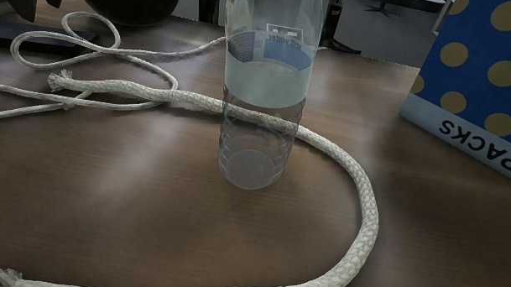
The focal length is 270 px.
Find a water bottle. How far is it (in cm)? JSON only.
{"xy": [255, 49], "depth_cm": 14.8}
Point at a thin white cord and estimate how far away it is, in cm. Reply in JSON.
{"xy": [91, 46], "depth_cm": 34.1}
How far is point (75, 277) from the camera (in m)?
0.165
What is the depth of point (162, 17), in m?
0.457
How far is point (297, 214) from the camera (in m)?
0.225
